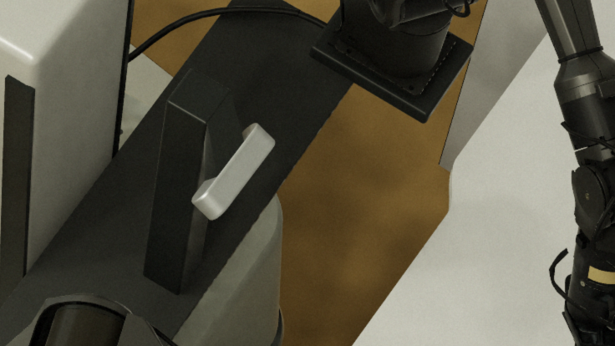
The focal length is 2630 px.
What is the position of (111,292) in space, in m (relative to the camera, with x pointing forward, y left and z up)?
(2.409, 0.179, -0.110)

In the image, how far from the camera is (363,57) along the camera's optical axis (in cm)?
252.6

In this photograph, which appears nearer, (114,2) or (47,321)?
(47,321)

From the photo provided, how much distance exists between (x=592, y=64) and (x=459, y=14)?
0.872 feet

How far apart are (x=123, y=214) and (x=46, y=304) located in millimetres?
530

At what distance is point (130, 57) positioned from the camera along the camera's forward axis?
257.6 cm

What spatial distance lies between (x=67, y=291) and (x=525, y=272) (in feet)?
1.431

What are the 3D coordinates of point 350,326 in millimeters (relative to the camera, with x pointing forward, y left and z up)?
(3273, -54, -191)

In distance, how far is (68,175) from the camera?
2.364 m

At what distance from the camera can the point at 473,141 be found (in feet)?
8.394

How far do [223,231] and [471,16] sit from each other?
1.130m

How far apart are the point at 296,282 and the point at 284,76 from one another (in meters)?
0.789

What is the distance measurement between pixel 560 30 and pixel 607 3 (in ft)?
1.782

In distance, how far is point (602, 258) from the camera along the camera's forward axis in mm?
2117

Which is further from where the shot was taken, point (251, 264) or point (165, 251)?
point (251, 264)

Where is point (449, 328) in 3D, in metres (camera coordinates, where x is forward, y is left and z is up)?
(2.460, -0.133, -0.146)

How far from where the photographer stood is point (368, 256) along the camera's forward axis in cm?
332.2

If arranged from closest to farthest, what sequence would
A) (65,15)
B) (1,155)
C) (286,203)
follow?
(65,15) < (1,155) < (286,203)

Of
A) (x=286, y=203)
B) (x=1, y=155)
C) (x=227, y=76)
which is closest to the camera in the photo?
(x=1, y=155)

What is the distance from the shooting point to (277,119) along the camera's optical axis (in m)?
2.515

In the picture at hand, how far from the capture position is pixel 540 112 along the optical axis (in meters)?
2.583

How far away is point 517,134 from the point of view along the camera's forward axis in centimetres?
256.8

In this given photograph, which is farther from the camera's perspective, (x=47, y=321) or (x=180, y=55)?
(x=180, y=55)
